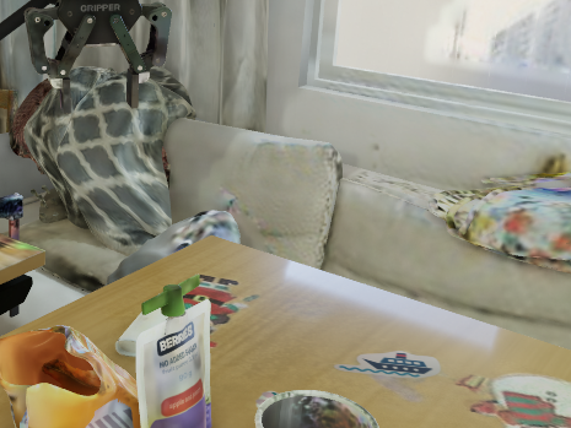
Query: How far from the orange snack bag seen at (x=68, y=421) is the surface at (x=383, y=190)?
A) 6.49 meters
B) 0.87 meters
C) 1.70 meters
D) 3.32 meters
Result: C) 1.70 meters
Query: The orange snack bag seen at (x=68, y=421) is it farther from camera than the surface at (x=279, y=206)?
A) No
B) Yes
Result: A) No
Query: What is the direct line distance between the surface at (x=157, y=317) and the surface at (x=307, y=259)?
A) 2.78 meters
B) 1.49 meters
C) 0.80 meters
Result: B) 1.49 meters
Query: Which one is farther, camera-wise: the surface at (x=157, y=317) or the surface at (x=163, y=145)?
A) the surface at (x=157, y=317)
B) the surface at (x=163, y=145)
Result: B) the surface at (x=163, y=145)
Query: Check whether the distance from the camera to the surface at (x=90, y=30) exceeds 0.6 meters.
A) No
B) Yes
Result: B) Yes
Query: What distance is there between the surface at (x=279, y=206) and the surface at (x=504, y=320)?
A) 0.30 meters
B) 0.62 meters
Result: B) 0.62 meters
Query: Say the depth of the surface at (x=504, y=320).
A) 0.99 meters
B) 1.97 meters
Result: B) 1.97 meters
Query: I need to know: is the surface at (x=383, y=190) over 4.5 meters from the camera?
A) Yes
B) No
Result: B) No
